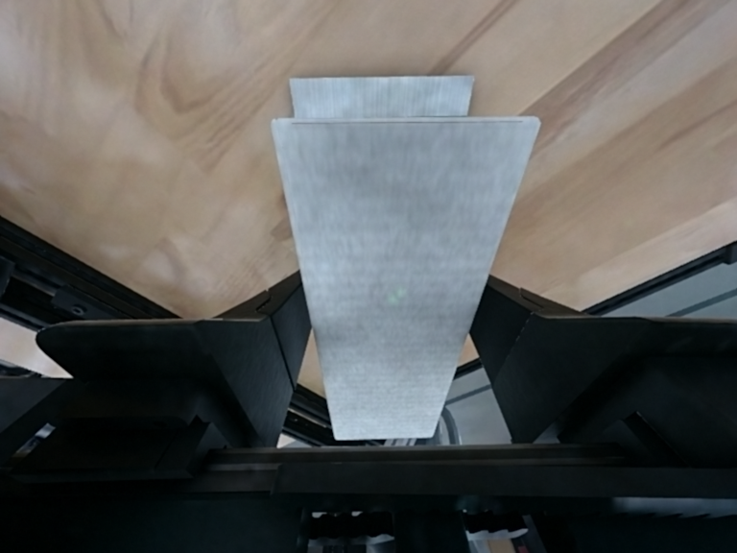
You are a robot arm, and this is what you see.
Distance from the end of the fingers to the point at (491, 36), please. 12.3 cm
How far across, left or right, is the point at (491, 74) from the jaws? 5.6 cm to the right
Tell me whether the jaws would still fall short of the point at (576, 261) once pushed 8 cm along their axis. no
